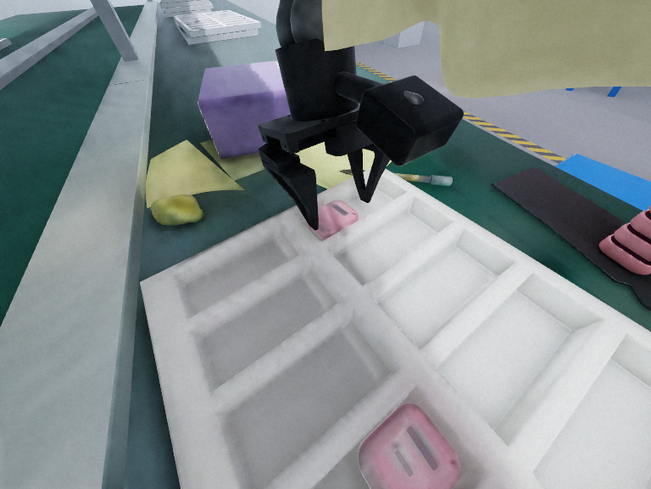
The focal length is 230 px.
Distance (the black mat strip at (577,226), the yellow paper sheet at (248,165)) = 0.422 m
the spot at pixel (554,86) → the spot at pixel (36,222) length = 0.491 m
distance from the spot at pixel (509,268) to the spot at pixel (333,104) = 0.194 m
front-most of the yellow paper sheet at (248,165), the black mat strip at (577,226) = the black mat strip
the spot at pixel (554,86) observed depth = 0.066 m
sensor-to-spot at pixel (509,268) distance = 0.195 m
nearer the camera, the spot at pixel (423,278) or the spot at pixel (339,216) = the spot at pixel (423,278)
viewer distance to the spot at pixel (36,222) = 0.296 m
